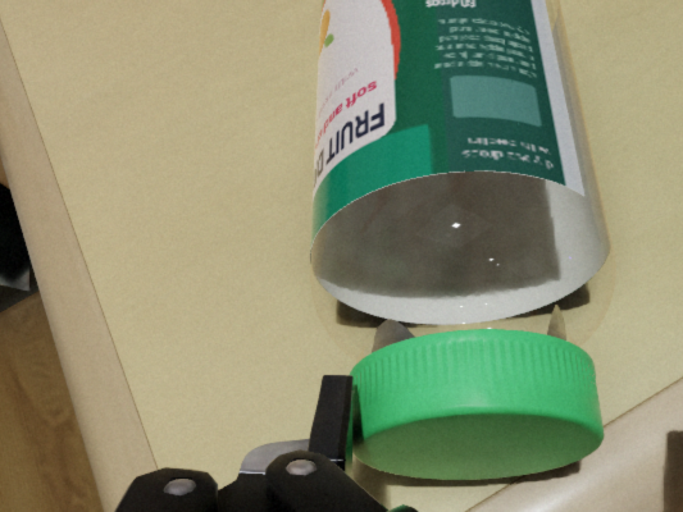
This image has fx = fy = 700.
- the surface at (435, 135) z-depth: 6.4 inches
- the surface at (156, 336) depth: 9.7 inches
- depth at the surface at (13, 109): 13.0 inches
